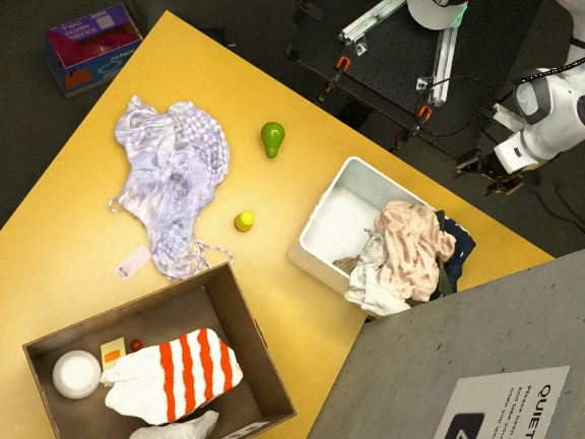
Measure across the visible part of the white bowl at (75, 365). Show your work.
Real size ≈ 10.7 cm
Edge pixels: (77, 350), (77, 398)
Size in pixels = 398 − 350 = 48 px
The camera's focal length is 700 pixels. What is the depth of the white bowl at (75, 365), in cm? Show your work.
Distance from the camera = focal length × real size / size in pixels = 700 × 10.7 / 48 = 156.0 cm
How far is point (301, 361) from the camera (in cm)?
179.4
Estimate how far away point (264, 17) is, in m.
2.932
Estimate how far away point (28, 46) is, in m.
2.679
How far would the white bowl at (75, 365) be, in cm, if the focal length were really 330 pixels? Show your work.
Distance from the camera = focal length × real size / size in pixels = 330 × 10.7 / 48 = 73.6 cm
